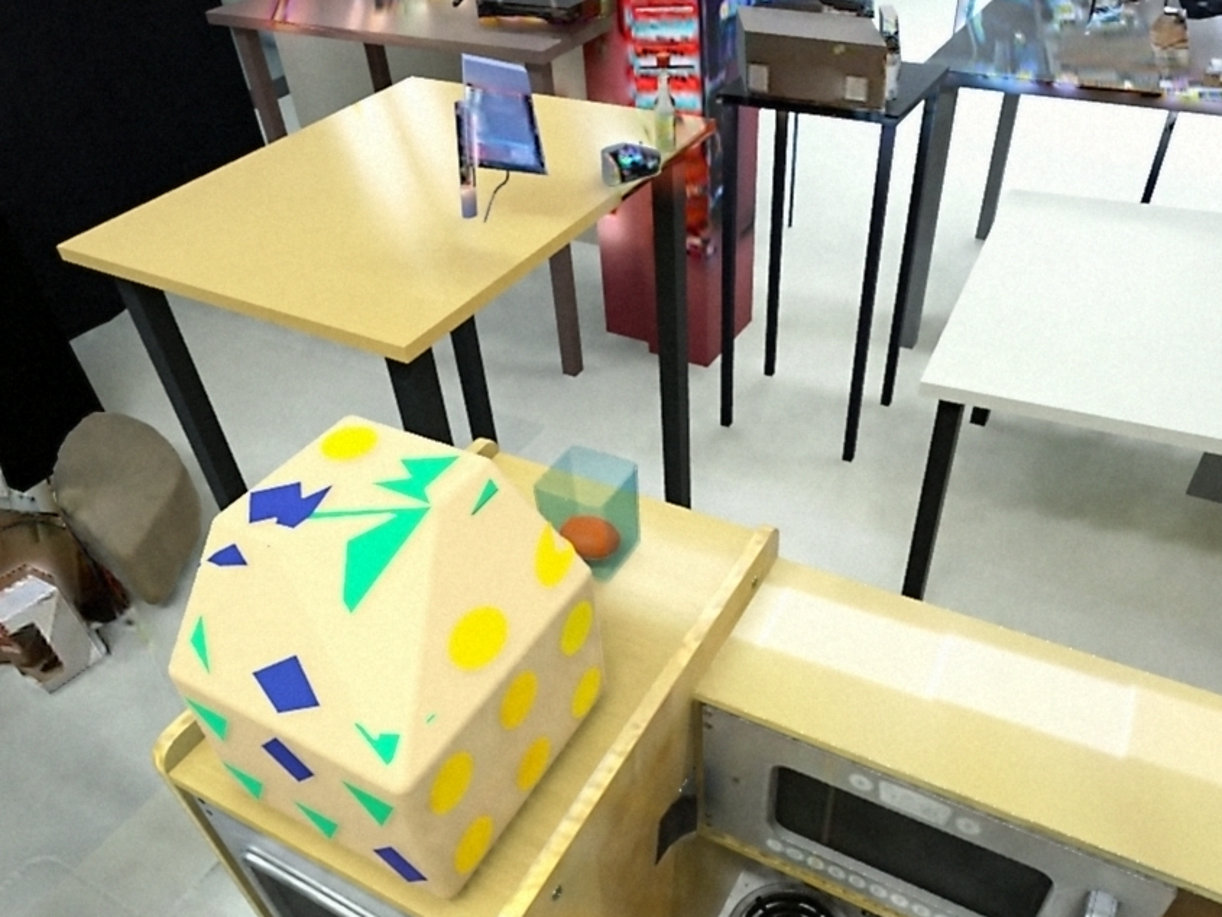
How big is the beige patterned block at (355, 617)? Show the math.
Actual size ≈ 24.0 cm
Opposite edges: (217, 517), (553, 760)
Size in the image = √((553 - 217)² + (760 - 517)²) = 415 px
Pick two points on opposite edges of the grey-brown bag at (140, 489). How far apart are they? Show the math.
Actual size ≈ 30.0 cm
Opposite edges: (85, 549), (176, 452)
Size in the image = √((176 - 85)² + (549 - 452)²) = 133 px
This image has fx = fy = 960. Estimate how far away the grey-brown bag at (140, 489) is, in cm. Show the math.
Distance = focal length · actual size / size in the image = 960 · 30.0 / 133 = 216.5 cm
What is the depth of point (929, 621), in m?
0.708
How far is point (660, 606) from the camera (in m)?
0.708
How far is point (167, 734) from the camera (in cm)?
62.7
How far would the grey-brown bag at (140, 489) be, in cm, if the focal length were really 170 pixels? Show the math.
Distance = focal length · actual size / size in the image = 170 · 30.0 / 133 = 38.3 cm
